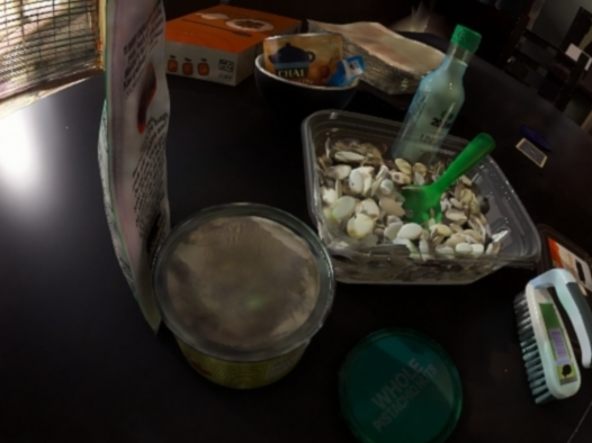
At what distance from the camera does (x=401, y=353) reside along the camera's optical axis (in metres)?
0.181

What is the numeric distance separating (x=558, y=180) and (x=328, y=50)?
47.8 cm

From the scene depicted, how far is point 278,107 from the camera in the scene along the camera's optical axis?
0.309m

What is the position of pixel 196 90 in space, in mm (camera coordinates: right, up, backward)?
(-132, 173, -379)

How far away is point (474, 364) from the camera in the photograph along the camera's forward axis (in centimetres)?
18.5

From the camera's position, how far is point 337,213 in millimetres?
189

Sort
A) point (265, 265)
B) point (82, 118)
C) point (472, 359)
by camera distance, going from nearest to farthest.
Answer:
point (265, 265)
point (472, 359)
point (82, 118)

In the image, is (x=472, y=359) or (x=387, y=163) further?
(x=387, y=163)

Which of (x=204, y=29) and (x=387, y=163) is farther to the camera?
(x=204, y=29)

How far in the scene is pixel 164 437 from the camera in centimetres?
13.1

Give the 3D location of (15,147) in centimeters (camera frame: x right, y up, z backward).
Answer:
(-33.2, 9.2, -26.2)

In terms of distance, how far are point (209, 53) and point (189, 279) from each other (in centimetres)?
34.9

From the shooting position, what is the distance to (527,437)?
14.5 cm

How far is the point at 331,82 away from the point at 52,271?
11.32 inches

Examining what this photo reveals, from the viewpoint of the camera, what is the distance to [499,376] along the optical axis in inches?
7.09

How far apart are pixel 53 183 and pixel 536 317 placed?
435 millimetres

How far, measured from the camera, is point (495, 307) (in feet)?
0.731
